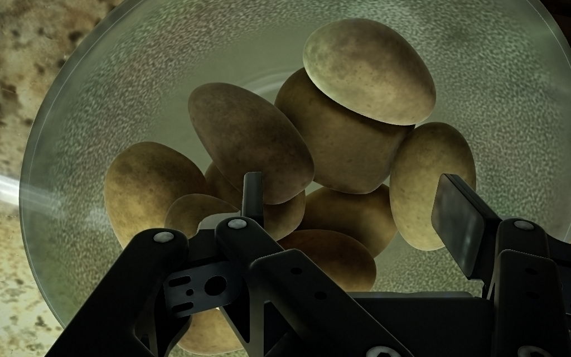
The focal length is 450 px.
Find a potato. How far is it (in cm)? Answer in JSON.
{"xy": [248, 122], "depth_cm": 23.2}
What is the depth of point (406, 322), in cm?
8.9
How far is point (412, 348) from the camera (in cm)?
8.3
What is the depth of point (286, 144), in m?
0.233
